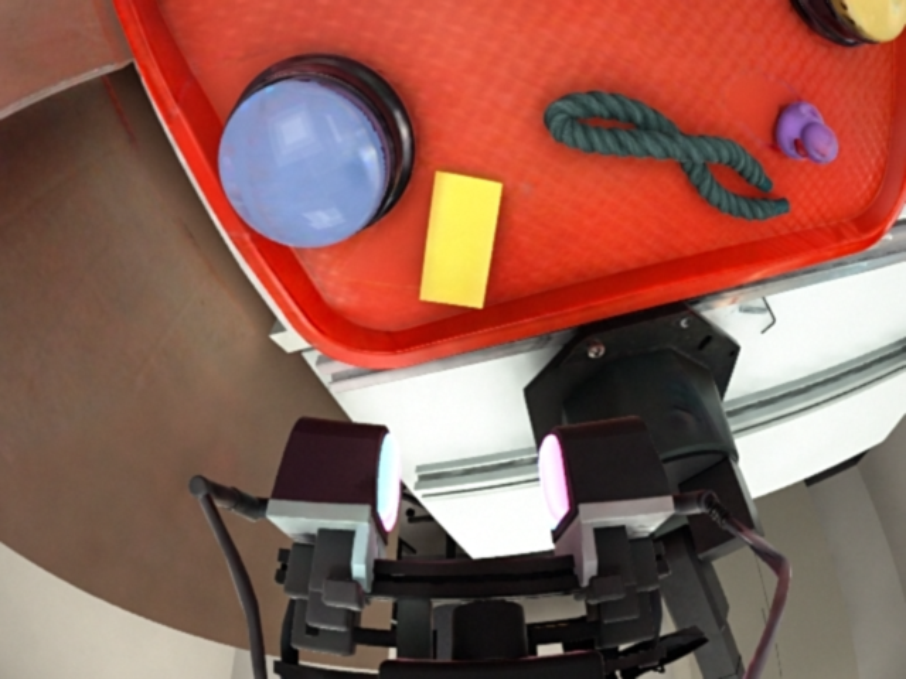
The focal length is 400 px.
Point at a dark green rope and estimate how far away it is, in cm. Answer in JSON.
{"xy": [661, 140], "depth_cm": 13.5}
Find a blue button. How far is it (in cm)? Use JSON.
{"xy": [339, 153], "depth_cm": 12.9}
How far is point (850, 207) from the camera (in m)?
0.156
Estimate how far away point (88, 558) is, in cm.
9.3
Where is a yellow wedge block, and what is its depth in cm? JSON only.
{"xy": [463, 273], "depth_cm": 18.7}
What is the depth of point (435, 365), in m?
0.246
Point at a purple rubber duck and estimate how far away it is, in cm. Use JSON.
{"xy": [797, 125], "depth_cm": 12.1}
